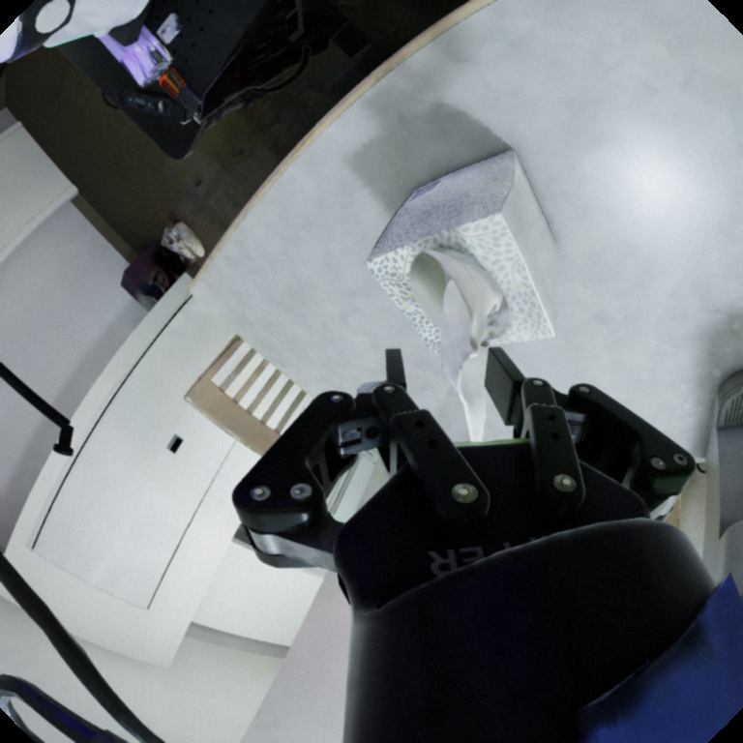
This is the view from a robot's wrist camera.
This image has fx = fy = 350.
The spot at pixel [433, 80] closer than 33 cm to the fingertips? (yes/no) yes
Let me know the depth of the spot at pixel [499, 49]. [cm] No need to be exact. 17 cm
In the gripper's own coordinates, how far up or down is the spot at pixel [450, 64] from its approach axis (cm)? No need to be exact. up: 21 cm
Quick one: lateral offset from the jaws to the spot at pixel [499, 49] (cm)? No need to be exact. right: 6 cm
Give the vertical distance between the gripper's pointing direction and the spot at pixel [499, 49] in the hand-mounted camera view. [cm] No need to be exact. up: 22 cm
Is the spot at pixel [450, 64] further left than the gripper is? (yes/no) no
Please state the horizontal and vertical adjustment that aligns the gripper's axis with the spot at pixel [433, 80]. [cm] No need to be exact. right: 1 cm, then up: 19 cm
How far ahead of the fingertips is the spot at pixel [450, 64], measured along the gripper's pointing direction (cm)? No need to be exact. 13 cm
